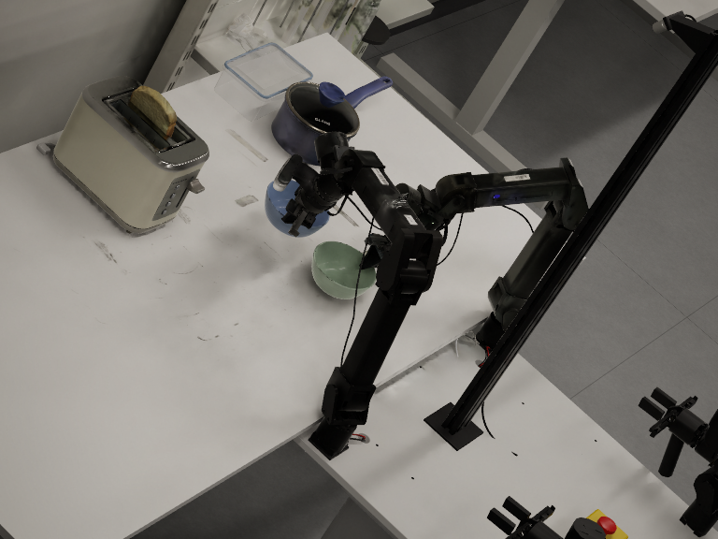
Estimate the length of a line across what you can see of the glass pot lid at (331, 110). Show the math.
Physical size ~ 16.9 cm
Opposite edges: (288, 88), (359, 124)
Size in the image = sqrt((359 - 288)**2 + (124 - 88)**2) = 80 px
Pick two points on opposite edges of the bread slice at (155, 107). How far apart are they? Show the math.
Physical size ~ 10.0 cm
Opposite edges: (136, 89), (174, 125)
Size in the image = sqrt((174 - 136)**2 + (125 - 89)**2) = 52 px
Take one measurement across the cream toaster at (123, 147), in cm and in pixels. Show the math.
Physical size ~ 27.2 cm
Opposite edges: (76, 104), (183, 202)
Size in the image = sqrt((183 - 76)**2 + (202 - 104)**2) = 145 px
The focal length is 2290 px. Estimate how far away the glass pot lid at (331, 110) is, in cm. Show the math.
Depth = focal length * physical size / size in the image = 2290 * 16.9 / 80 = 483.8 cm
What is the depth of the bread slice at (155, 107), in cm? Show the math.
Depth = focal length * physical size / size in the image = 2290 * 10.0 / 52 = 440.4 cm
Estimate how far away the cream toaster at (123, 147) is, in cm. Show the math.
Depth = focal length * physical size / size in the image = 2290 * 27.2 / 145 = 429.6 cm
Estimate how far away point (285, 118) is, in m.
4.75
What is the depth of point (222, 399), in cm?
408.5
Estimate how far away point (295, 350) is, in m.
4.29
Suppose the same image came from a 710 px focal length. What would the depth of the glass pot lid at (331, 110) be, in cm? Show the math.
Depth = focal length * physical size / size in the image = 710 * 16.9 / 80 = 150.0 cm
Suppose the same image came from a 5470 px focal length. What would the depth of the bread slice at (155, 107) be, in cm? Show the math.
Depth = focal length * physical size / size in the image = 5470 * 10.0 / 52 = 1051.9 cm
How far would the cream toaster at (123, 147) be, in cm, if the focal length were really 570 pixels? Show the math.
Depth = focal length * physical size / size in the image = 570 * 27.2 / 145 = 106.9 cm
